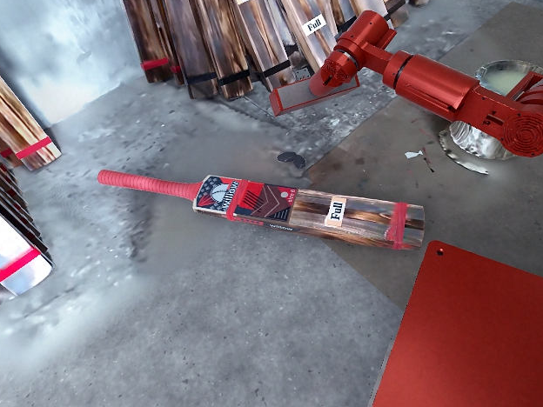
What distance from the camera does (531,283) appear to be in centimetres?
50.6

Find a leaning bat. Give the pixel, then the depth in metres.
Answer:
(5,113), 1.039 metres

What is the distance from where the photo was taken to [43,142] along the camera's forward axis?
1129mm

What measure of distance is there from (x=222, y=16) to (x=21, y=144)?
28.37 inches

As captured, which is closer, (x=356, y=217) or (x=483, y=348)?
(x=483, y=348)

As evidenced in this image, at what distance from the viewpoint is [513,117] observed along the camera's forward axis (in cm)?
44.3

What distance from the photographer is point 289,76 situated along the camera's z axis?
1.244 m

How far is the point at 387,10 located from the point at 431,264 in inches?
45.79

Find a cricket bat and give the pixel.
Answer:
(291,204)

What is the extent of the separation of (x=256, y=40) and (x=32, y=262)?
2.918 ft

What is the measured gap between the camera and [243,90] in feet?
4.091

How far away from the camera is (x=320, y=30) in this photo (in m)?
1.151

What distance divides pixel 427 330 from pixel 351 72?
1.241 ft

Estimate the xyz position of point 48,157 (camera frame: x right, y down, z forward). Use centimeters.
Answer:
(-70.5, -14.4, 115.9)

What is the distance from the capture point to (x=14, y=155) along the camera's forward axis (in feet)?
3.771

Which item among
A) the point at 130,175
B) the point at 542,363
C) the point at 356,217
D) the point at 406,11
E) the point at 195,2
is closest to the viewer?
the point at 542,363

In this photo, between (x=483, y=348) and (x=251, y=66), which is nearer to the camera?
(x=483, y=348)

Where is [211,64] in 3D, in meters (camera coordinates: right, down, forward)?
(-0.203, -0.467, 1.234)

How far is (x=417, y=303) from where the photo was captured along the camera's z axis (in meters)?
0.507
